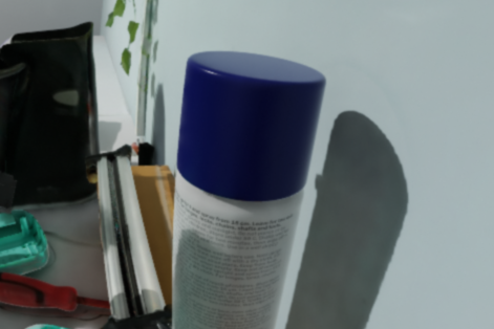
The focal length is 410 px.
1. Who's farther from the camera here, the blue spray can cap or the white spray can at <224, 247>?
The white spray can
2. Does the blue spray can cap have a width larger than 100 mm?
No
